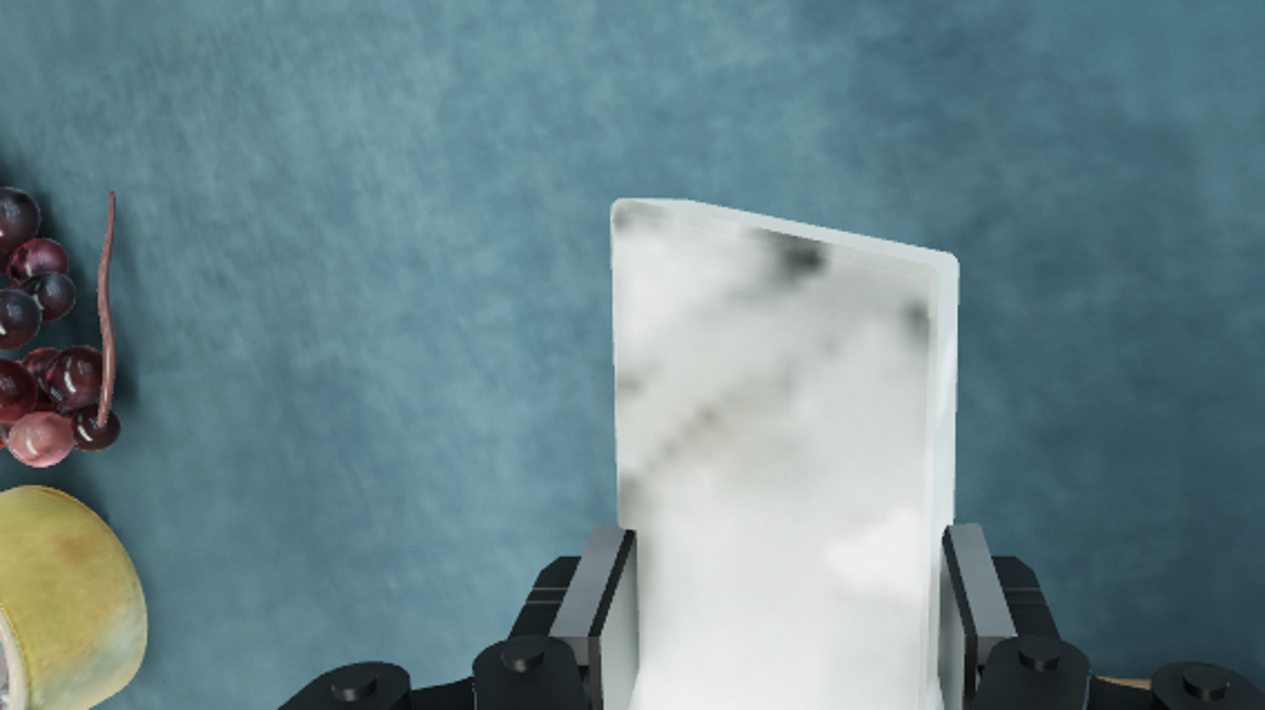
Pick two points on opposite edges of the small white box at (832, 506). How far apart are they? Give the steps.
Actual span: about 5.1 cm
Opposite edges: (617, 506), (952, 506)
Apparent span = 952 - 617 = 335 px
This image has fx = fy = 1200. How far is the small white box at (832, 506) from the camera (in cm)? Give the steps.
Distance from the camera = focal length * actual span / apparent span = 1200 * 5.1 / 335 = 18.3 cm
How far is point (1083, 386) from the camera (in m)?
0.33
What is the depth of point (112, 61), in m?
0.42
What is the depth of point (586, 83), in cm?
36.3
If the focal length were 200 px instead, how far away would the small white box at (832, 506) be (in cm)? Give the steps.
Distance from the camera = focal length * actual span / apparent span = 200 * 5.1 / 335 = 3.0 cm
